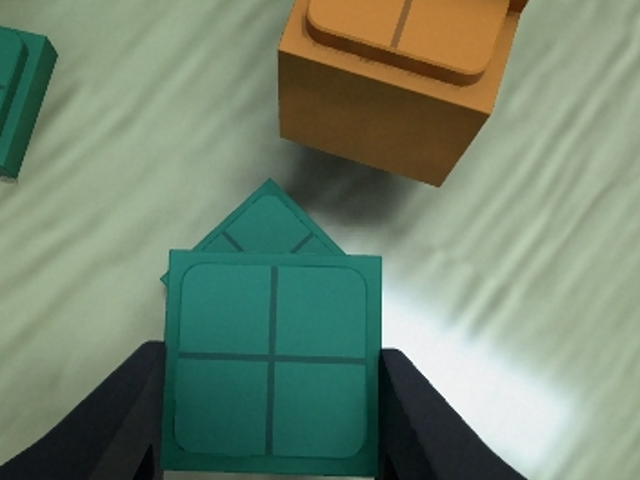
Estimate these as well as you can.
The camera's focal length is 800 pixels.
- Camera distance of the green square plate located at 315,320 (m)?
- That's 0.112 meters.
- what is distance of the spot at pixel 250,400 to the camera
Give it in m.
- The depth is 0.110 meters.
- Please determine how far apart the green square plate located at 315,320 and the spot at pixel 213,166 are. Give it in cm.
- Close to 7.7 centimeters.
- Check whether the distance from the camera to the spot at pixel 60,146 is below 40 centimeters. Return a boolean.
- true
